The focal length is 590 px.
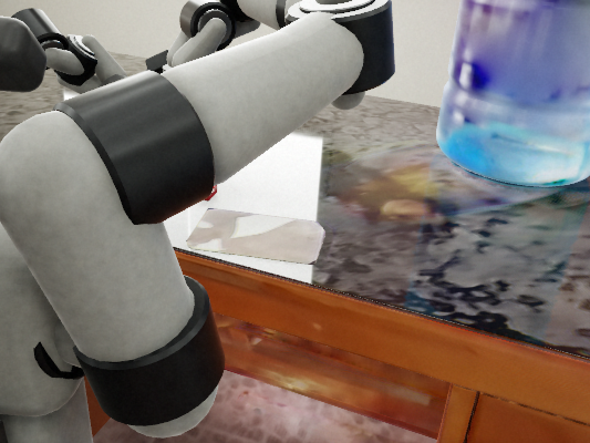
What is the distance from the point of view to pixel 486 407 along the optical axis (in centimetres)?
59.5

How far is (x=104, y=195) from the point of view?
316mm

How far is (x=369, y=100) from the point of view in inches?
48.62

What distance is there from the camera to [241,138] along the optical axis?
36.7cm

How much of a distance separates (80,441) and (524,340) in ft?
1.327

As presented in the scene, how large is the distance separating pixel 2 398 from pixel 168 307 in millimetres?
142

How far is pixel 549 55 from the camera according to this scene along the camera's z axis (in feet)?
2.525

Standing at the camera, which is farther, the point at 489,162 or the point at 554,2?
the point at 489,162

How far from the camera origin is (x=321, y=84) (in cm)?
41.9

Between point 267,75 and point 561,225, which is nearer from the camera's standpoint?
point 267,75

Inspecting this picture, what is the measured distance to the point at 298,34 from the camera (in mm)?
422

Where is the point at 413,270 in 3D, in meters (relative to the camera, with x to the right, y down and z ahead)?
(0.131, 0.054, 0.652)

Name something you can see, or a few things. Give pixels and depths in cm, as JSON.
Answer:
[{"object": "flat rectangular card", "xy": [238, 239], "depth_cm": 68.5}]

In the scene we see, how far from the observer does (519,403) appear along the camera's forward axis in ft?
1.908

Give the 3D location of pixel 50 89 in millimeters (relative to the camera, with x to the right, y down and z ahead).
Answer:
(-476, -258, 1163)

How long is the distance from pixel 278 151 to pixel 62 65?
334mm

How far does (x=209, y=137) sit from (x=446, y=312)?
13.32 inches

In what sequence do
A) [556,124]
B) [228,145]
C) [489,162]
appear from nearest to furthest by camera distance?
[228,145], [556,124], [489,162]
